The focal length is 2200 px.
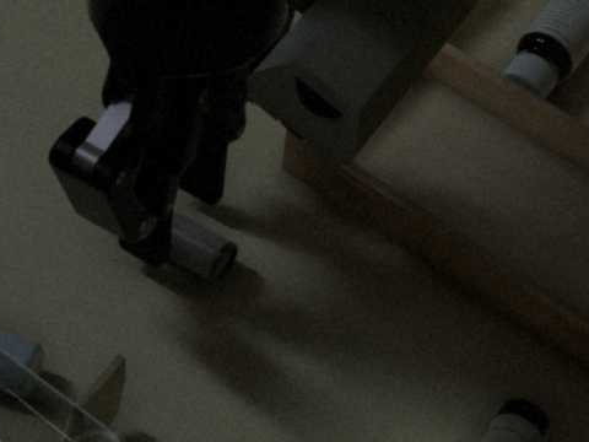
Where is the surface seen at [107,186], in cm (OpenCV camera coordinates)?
(-6.8, -1.3, 79.6)

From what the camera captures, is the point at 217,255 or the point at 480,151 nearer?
the point at 217,255

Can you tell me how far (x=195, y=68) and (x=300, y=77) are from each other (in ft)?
0.252

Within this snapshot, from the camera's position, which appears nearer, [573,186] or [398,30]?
[398,30]

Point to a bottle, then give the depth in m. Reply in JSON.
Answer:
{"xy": [557, 39], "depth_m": 0.968}

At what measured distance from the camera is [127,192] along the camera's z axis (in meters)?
0.814

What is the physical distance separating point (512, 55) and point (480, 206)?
93mm

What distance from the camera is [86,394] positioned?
2.657ft

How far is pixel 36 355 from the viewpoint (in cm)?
85.2

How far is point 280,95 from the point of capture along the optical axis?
72.3 cm

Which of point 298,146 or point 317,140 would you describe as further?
point 298,146

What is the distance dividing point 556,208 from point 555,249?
0.076 feet

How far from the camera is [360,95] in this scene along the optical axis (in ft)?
2.372

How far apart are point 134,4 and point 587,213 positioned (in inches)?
10.30

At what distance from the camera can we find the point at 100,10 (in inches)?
31.03

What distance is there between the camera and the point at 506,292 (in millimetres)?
897

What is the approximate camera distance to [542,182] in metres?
0.953

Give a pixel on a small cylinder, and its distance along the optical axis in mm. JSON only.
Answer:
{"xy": [199, 257], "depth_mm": 897}

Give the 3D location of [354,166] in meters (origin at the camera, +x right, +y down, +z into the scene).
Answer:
(0.025, -0.023, 0.921)
